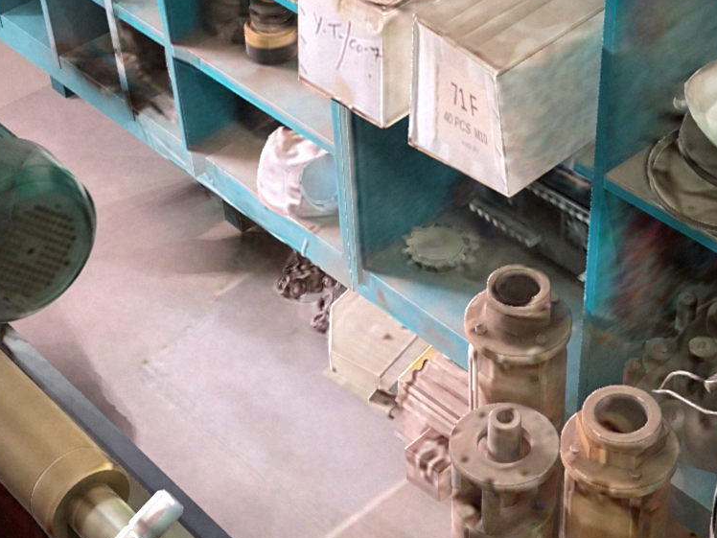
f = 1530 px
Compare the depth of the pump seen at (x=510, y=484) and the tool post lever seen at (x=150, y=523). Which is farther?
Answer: the pump
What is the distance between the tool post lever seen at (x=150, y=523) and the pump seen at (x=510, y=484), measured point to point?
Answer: about 1.04 meters
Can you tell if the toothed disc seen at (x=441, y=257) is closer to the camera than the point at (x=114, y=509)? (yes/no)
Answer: no
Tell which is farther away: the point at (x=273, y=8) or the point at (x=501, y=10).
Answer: the point at (x=273, y=8)
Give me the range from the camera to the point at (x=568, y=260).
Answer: about 2.28 meters
